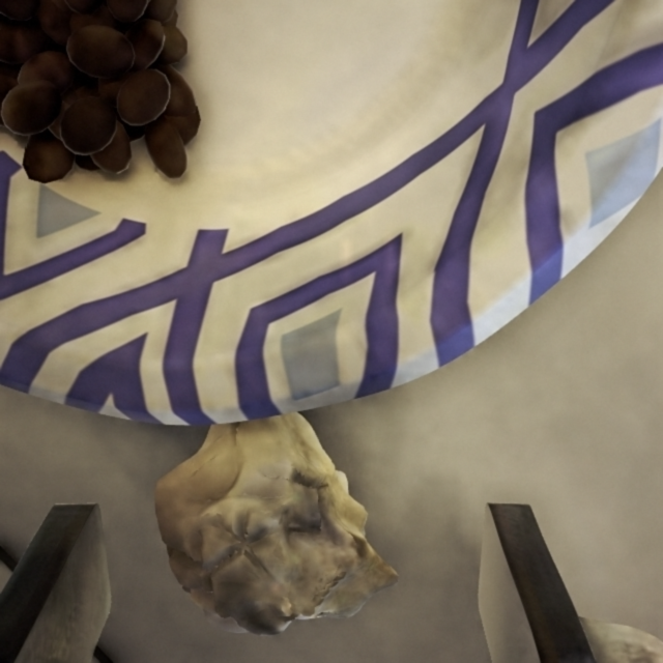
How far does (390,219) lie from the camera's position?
119 millimetres

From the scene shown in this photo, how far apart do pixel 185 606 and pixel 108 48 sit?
0.131 metres

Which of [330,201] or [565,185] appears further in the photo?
[330,201]

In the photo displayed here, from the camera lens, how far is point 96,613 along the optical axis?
0.129 meters

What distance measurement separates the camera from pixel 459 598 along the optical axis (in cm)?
17.6

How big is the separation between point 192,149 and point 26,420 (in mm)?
76

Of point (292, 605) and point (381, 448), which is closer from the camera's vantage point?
point (292, 605)

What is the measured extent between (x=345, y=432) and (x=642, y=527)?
63 mm

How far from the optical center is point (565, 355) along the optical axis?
14.6 cm

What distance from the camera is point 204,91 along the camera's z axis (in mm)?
135

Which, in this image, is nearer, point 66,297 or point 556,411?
point 66,297

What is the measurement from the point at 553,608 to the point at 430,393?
0.184ft

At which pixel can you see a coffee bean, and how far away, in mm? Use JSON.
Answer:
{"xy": [77, 125], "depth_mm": 127}

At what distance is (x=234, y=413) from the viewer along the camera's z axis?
0.120 meters

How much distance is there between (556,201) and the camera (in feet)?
0.323

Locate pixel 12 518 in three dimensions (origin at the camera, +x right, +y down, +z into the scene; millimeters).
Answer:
(-76, 45, 189)

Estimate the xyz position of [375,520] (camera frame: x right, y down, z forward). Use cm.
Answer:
(0.9, 4.1, 17.0)

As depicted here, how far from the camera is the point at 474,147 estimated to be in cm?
11.1
